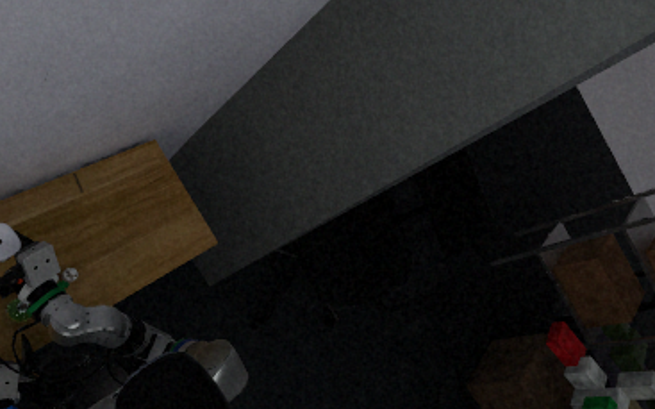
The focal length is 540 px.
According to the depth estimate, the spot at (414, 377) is 8 feet from the camera.
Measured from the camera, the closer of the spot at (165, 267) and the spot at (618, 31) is the spot at (618, 31).
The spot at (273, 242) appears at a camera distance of 5 feet.
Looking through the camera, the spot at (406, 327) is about 8 feet away.
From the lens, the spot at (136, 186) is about 4 feet away.
